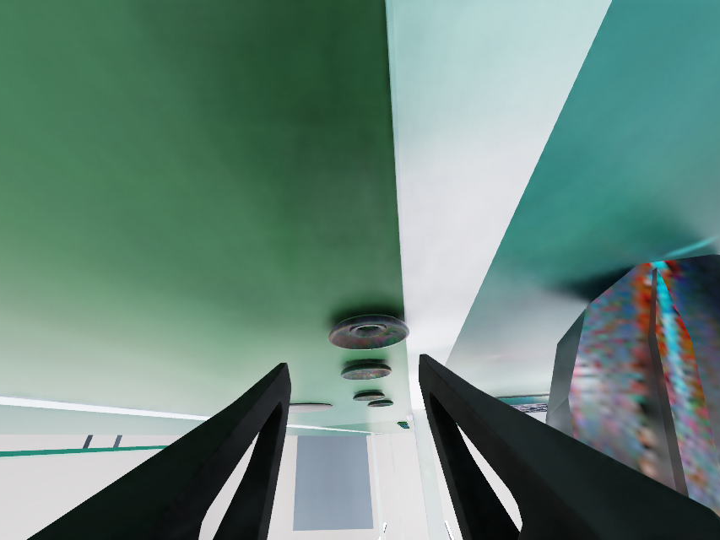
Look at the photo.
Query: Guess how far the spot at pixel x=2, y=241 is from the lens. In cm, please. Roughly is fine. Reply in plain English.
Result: Maybe 6 centimetres.
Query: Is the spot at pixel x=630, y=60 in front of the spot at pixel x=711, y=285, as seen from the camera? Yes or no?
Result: Yes.
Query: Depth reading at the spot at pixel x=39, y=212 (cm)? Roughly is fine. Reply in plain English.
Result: The camera is 6 centimetres from the spot at pixel x=39, y=212.
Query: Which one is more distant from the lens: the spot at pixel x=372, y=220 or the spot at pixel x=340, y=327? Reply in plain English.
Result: the spot at pixel x=340, y=327
